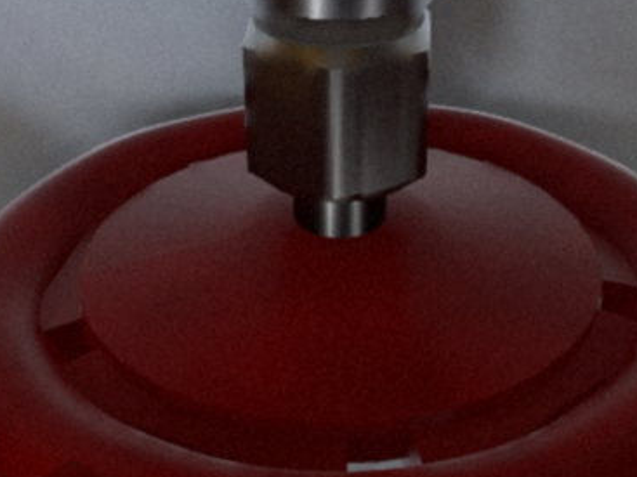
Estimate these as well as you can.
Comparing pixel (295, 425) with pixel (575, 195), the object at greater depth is pixel (575, 195).
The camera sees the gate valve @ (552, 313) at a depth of 9.7cm.
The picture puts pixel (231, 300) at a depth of 9.7cm.
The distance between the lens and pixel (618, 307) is 10.5cm.
